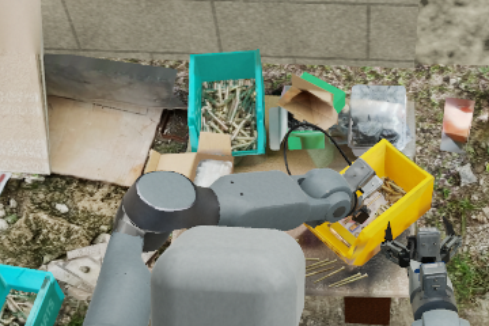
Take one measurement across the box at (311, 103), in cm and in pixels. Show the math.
Physical size ~ 9.4 cm
Endpoints: (304, 119), (323, 81)
Apparent size = sqrt((323 - 304)**2 + (119 - 81)**2) = 42 px
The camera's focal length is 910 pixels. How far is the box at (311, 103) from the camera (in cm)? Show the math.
Depth = focal length * physical size / apparent size = 910 * 9.4 / 42 = 203.7 cm
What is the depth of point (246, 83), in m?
2.12
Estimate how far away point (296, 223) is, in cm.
157.8
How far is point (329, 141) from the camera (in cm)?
206.0
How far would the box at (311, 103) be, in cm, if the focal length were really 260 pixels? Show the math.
Depth = focal length * physical size / apparent size = 260 * 9.4 / 42 = 58.2 cm
